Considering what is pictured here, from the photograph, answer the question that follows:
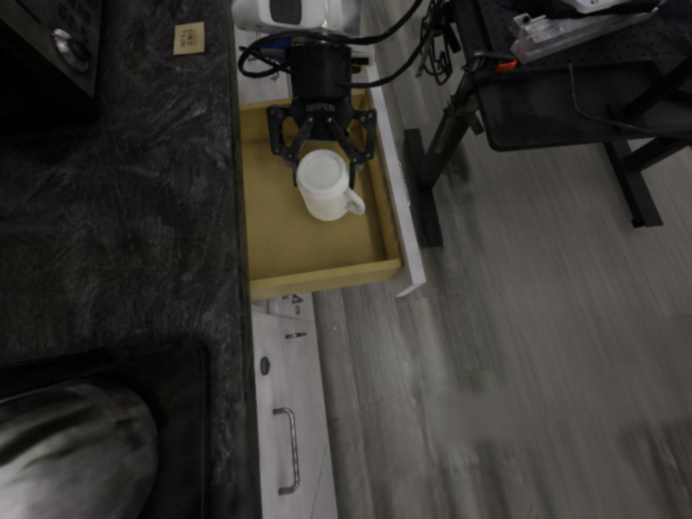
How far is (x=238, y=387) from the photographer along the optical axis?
285 mm

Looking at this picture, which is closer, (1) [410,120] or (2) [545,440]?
(2) [545,440]

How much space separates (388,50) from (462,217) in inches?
43.49

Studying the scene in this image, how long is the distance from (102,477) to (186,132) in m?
0.386

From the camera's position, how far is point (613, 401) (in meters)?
1.057

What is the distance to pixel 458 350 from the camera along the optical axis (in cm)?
111.4

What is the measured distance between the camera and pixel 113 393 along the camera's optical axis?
0.247m

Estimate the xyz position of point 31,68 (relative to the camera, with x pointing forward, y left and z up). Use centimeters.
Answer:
(29.8, 35.7, 21.6)

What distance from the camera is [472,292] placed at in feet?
3.859

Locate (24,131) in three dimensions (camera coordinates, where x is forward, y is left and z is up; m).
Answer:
(0.374, 0.457, 0.183)

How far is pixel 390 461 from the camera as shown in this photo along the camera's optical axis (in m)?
1.014

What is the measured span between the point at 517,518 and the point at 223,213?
1.425 m

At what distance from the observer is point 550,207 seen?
127.5cm

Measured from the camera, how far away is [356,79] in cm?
149.2

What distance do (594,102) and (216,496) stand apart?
2.835 feet

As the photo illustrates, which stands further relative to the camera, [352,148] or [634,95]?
[634,95]

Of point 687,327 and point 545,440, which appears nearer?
point 545,440
